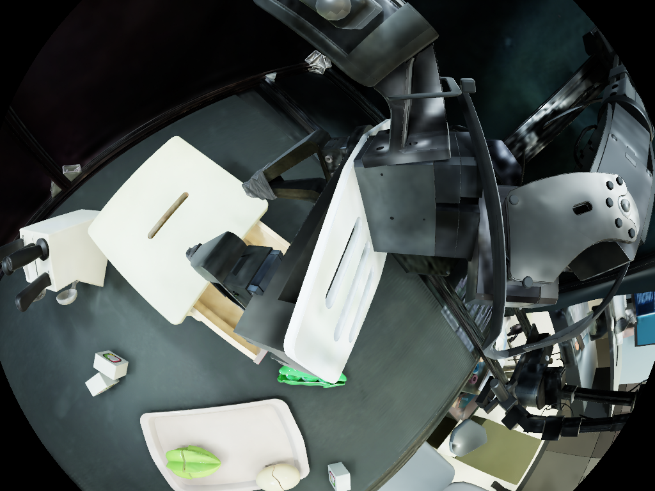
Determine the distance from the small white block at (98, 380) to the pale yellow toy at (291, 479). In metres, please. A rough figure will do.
about 0.28m
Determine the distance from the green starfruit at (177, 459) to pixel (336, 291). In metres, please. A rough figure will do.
about 0.34m
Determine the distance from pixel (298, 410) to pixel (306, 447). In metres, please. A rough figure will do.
about 0.07m
